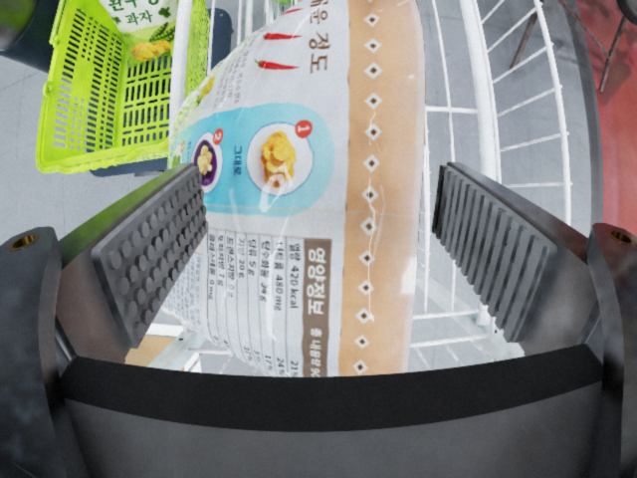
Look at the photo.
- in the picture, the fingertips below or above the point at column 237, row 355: above
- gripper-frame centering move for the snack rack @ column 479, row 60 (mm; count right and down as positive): [+132, -65]
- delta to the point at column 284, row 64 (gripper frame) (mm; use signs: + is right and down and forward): [-11, -40, +7]
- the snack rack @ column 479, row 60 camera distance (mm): 218
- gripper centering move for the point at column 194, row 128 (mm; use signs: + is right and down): [-50, -18]
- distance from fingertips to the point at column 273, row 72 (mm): 41
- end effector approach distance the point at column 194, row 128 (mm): 28
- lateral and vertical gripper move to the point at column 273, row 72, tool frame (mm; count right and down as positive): [-15, -37]
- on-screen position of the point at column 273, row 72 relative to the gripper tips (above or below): above
